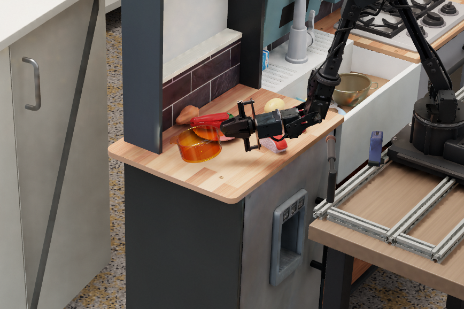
Q: What depth would a depth sensor at the camera report for the knob @ (427, 19) (meters)?
A: 2.70
Q: How far should the jaws open to grab the clear amber pot @ (205, 136) (meters)?
A: 0.09
Q: What is the true 3D distance from the knob @ (427, 19) to the tap spout @ (300, 21) (meters)?
A: 0.36
